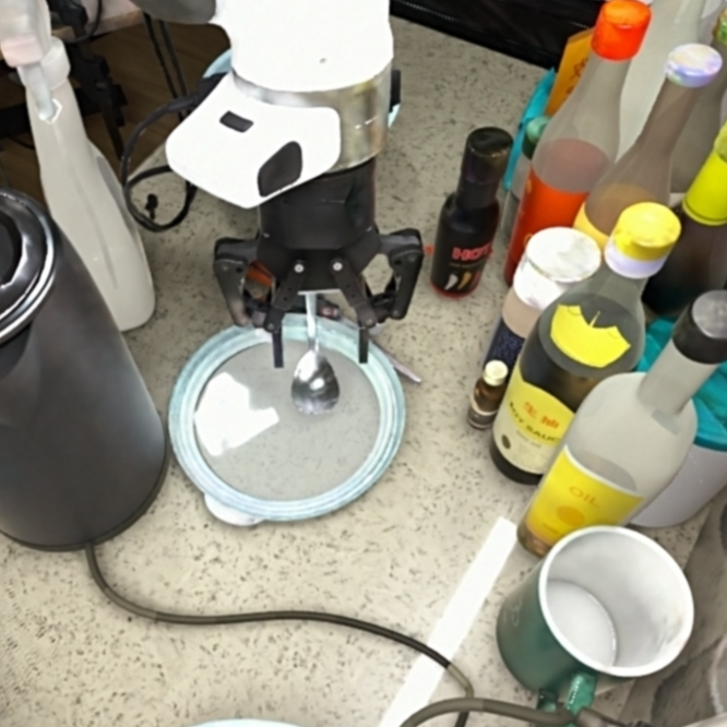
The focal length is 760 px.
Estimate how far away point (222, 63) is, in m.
0.717
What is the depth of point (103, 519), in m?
0.550
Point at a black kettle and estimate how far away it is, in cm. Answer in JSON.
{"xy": [7, 392], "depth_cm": 38.4}
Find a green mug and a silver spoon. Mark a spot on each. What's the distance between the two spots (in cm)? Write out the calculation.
Green mug: at (620, 606), depth ~ 51.8 cm
Silver spoon: at (307, 401), depth ~ 62.5 cm
Offset in the image plane ~ 25.6 cm
Depth offset = 62.5 - 51.8 = 10.7 cm
Distance = sqrt(offset in the image plane**2 + depth offset**2) = sqrt(25.6**2 + 10.7**2) = 27.7 cm
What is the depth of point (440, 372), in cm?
64.3
